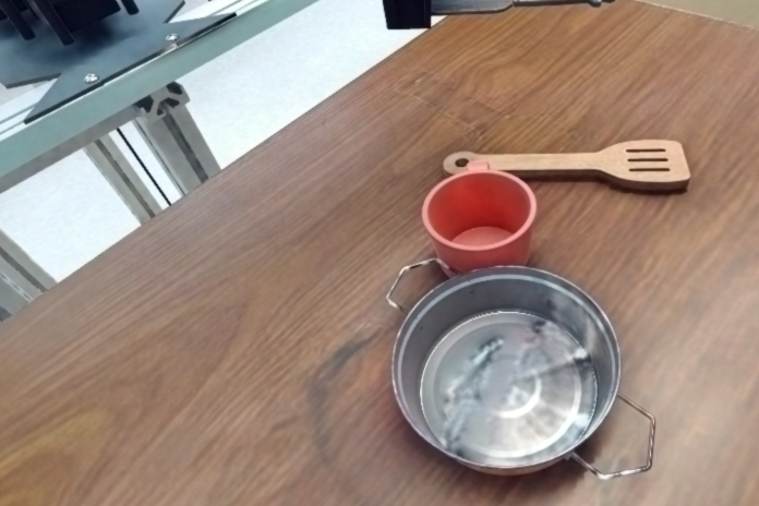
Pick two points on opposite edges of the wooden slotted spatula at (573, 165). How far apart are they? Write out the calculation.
Physical span ≈ 15.3 cm
Edge pixels: (443, 165), (687, 165)
Apparent span = 687 - 443 = 244 px
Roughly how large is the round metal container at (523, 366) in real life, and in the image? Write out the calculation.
Physical span ≈ 10.1 cm
Edge pixels: (391, 363), (621, 372)
Apparent span = √((621 - 391)² + (372 - 363)²) = 230 px
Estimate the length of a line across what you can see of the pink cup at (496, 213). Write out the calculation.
Physical span ≈ 5.8 cm
Edge pixels: (423, 223), (536, 209)
Apparent span = √((536 - 423)² + (223 - 209)²) = 114 px
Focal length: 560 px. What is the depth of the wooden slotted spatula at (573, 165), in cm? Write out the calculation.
Distance from the camera = focal length × physical span / apparent span = 560 × 15.3 / 244 = 35.1 cm
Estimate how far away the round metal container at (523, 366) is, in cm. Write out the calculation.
Distance from the camera = focal length × physical span / apparent span = 560 × 10.1 / 230 = 24.6 cm
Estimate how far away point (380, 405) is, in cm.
26.8
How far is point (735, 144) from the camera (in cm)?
36.3
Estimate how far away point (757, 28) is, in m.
0.45
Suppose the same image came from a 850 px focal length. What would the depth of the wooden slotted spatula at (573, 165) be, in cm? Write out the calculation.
Distance from the camera = focal length × physical span / apparent span = 850 × 15.3 / 244 = 53.3 cm
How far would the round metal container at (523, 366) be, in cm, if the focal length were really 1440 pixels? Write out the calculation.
Distance from the camera = focal length × physical span / apparent span = 1440 × 10.1 / 230 = 63.2 cm
